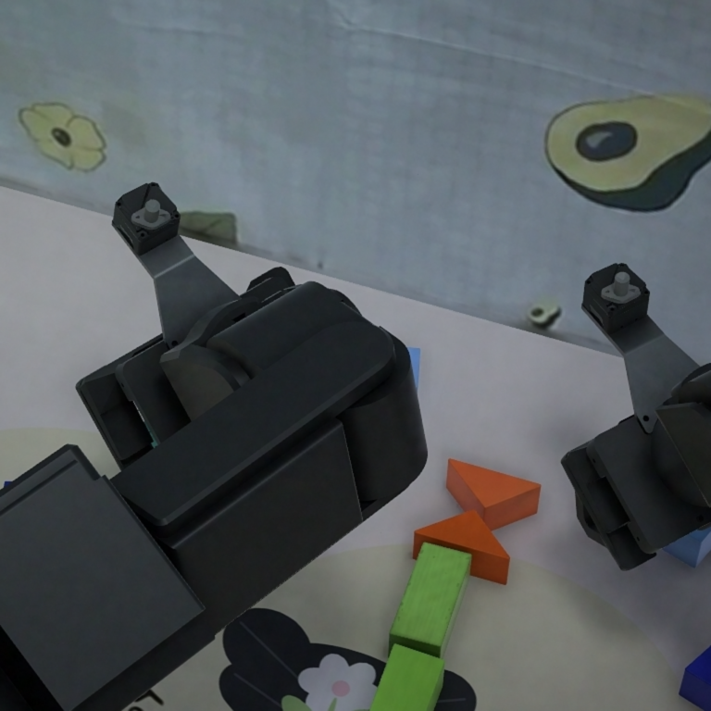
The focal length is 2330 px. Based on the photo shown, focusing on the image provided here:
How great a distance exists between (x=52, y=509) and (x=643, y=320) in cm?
36.5

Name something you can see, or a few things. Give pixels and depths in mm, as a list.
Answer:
- orange triangular block (478, 494): 1276 mm
- green rectangular block (431, 620): 1228 mm

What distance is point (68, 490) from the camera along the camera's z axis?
0.982 m

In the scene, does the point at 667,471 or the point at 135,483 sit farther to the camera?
the point at 667,471

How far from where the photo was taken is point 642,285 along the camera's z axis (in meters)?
1.190

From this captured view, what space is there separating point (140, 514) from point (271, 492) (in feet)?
0.196

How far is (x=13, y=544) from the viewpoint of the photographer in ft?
3.170

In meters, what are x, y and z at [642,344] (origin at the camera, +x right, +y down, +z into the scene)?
(0.147, -0.005, 1.192)

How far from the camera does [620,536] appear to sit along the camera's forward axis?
1194 millimetres

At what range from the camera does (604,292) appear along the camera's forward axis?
118.4cm

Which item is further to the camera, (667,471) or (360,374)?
(667,471)

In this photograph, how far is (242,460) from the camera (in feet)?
3.323

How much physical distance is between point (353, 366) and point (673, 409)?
0.538 ft

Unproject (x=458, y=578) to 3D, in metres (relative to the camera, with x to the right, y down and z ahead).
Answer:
(0.055, 0.119, 1.244)

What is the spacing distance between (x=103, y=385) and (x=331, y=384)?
187 millimetres

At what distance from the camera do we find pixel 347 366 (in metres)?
1.051

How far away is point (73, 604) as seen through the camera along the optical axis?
3.172 feet

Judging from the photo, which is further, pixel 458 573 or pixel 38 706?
pixel 458 573
